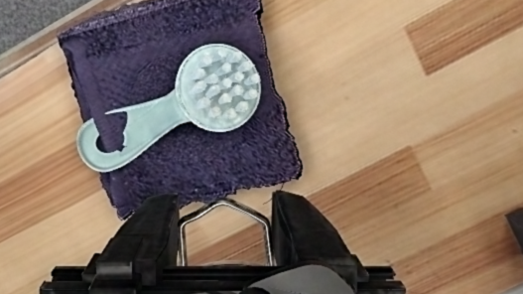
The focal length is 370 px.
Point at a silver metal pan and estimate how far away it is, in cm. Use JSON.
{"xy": [193, 217], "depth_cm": 14.1}
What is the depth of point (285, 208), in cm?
13.3
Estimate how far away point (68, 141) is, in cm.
20.6
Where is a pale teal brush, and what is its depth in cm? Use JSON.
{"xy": [222, 97], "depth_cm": 16.5}
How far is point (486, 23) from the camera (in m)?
0.194
